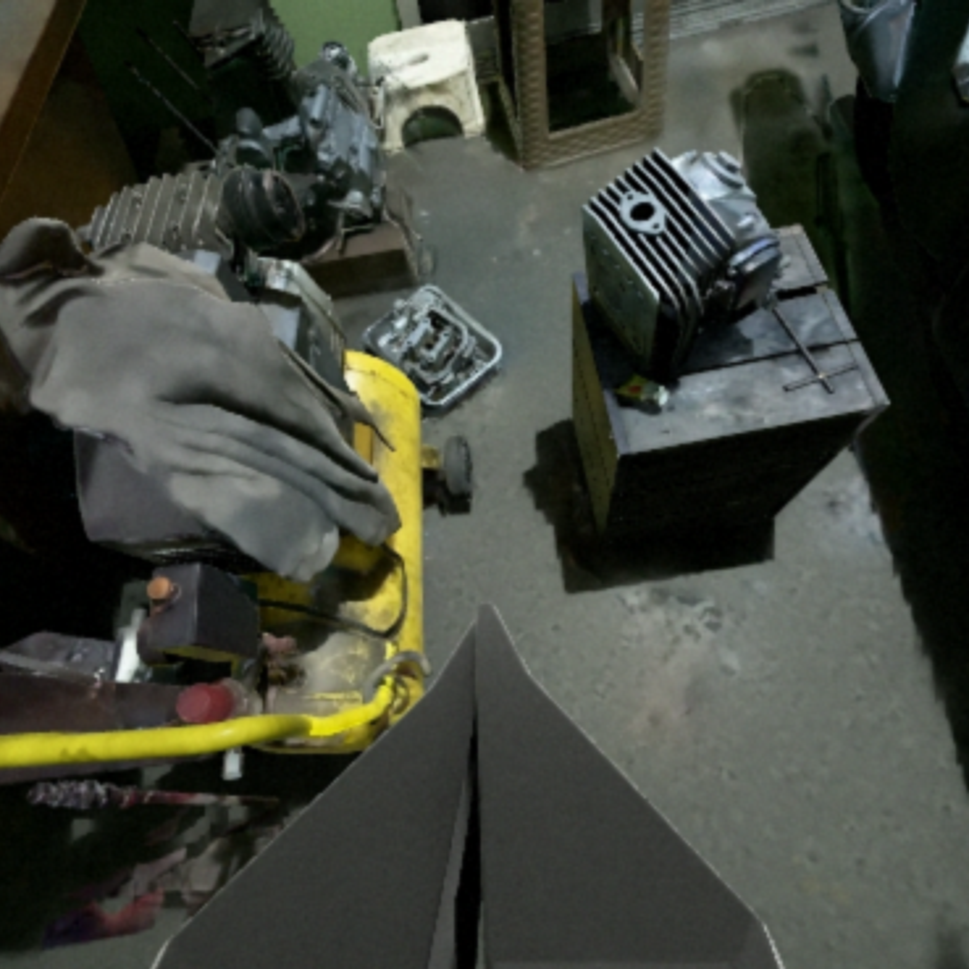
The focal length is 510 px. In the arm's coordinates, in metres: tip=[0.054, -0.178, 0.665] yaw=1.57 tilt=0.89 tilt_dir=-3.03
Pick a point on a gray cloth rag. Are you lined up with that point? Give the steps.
Gray cloth rag: pixel (229, 452)
Spot straight below the gripper: (560, 703)
Offset right in the image ~ -0.240 m
Offset up in the image ~ 0.177 m
Image right, in the arm's axes = (cos(yaw), sin(yaw)) = (cos(1.57), sin(1.57)) = (0.001, 1.000)
Image up, in the arm's axes = (-sin(yaw), cos(yaw)) = (-1.000, 0.001)
Move = offset right * image right + offset up * image up = -0.240 * (0.001, 1.000) + 0.177 * (-1.000, 0.001) = (-0.177, -0.240) m
Target = tip + move = (0.054, -0.178) + (-0.177, -0.240) = (-0.123, -0.418) m
Length of the move = sqrt((-0.177)**2 + (-0.240)**2) = 0.298 m
Lined up (within 0.02 m)? 0.298 >= 0.02, so no
